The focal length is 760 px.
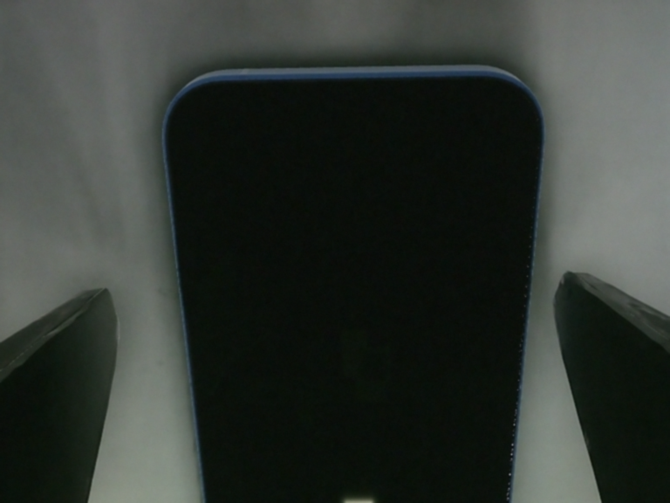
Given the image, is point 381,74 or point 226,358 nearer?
point 381,74

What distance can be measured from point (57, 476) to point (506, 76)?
0.101 meters

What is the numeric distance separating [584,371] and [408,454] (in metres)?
0.049

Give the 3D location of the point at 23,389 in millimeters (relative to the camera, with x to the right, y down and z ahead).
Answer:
(-44, 20, 107)

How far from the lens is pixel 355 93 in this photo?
5.36 inches

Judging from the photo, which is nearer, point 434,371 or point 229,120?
point 229,120

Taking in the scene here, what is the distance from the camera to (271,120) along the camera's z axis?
138 mm

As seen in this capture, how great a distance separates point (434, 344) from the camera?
6.16 inches

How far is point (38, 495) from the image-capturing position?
11.2 cm

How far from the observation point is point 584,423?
13.8 cm

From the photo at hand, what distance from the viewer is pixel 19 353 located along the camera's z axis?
4.37 inches

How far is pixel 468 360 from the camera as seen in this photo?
0.158 meters

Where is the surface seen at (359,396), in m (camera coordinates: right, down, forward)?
(0.005, 0.031, 0.162)

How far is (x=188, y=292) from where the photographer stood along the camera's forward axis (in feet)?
0.501

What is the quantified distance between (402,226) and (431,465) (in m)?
0.058

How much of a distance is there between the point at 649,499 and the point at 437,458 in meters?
0.062
